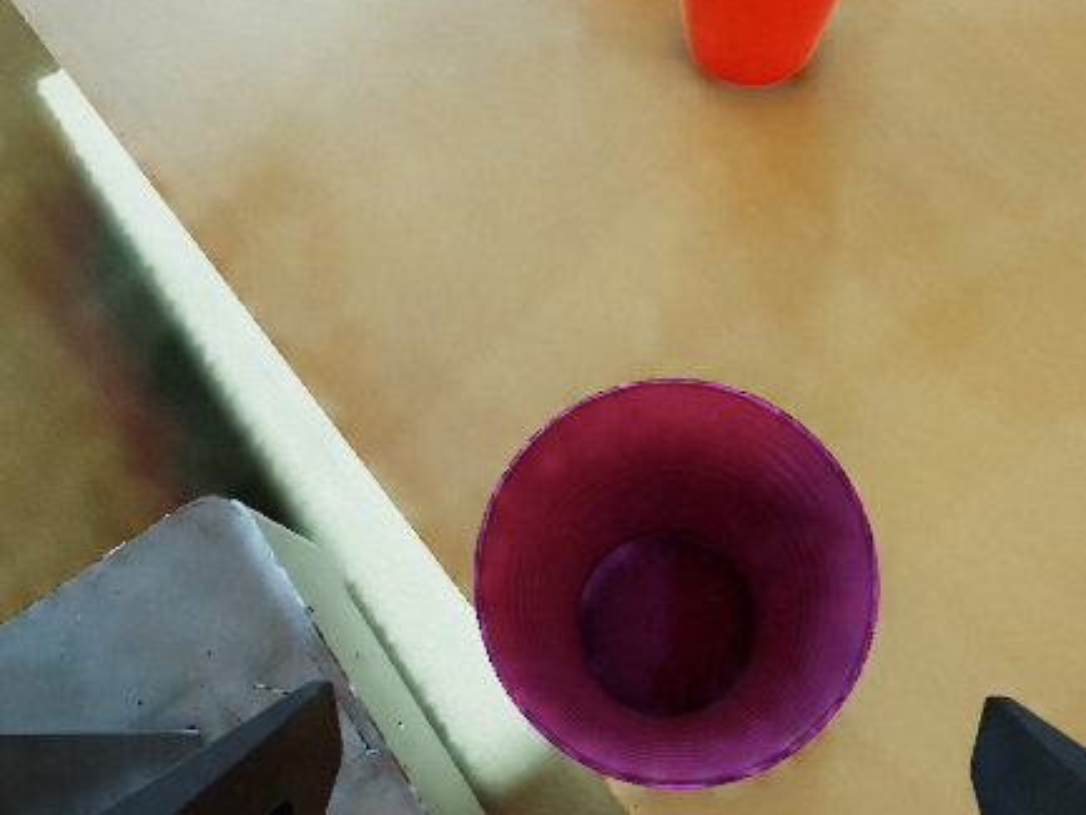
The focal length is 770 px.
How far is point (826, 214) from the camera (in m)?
0.28
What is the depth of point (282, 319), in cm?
26.7
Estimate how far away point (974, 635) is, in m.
0.22
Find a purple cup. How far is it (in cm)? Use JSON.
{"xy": [610, 585], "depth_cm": 22.6}
